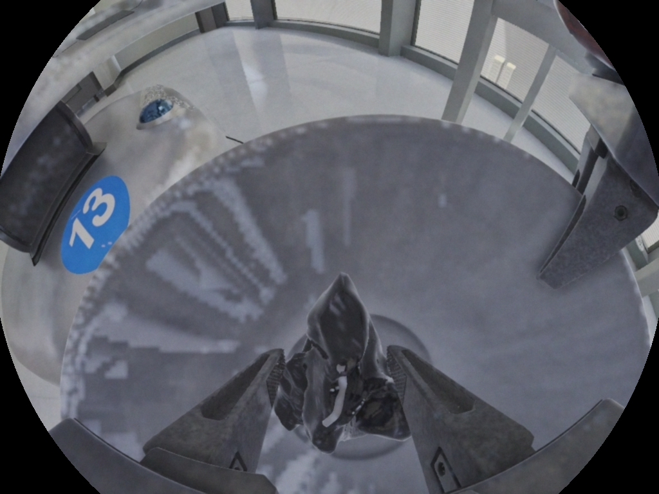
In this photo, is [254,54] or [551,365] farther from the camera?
[254,54]

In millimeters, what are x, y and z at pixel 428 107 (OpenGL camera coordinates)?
(306, 432, -585)

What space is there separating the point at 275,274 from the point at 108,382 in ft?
0.30

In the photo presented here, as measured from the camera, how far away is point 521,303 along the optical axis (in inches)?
3.97

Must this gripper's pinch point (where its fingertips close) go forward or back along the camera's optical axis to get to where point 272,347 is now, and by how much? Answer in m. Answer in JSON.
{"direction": "forward", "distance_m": 0.097}

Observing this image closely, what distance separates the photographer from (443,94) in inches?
25.06

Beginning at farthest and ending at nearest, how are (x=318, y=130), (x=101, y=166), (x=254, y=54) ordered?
(x=254, y=54) > (x=101, y=166) > (x=318, y=130)

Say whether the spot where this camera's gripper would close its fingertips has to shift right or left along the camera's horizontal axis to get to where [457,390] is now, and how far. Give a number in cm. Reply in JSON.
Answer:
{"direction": "right", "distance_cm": 3.3}

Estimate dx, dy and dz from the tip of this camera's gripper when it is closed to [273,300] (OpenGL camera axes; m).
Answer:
(-0.036, 0.016, -0.044)

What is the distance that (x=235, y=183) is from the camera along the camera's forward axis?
0.200 feet

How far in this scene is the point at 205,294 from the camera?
0.08m

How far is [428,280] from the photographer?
0.15 m

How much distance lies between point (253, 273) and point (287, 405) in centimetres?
12.2

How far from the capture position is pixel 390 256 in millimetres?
138

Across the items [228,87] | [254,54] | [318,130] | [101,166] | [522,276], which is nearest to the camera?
[318,130]

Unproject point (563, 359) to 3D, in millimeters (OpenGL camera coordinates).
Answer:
(131, -63, -71)

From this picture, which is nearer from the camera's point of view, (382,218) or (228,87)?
(382,218)

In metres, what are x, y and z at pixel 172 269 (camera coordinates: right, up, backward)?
(-0.050, -0.007, -0.062)

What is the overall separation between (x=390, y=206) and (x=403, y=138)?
0.04 m

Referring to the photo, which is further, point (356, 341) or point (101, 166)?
point (101, 166)

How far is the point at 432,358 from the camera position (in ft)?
0.77

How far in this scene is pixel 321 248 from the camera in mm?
116

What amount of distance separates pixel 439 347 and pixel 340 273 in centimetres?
19.2

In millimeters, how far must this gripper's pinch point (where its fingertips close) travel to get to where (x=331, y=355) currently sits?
14

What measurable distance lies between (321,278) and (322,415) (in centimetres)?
8.5

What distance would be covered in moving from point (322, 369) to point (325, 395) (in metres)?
0.01

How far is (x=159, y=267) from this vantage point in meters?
0.06
